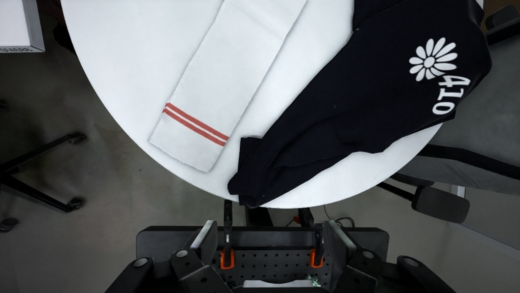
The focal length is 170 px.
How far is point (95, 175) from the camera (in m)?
1.023
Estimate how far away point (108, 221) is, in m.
1.059
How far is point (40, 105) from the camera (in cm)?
95.1
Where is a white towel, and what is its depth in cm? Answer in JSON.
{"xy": [189, 122], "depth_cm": 34.9}
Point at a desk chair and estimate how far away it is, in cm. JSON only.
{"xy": [12, 167], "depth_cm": 86.1}
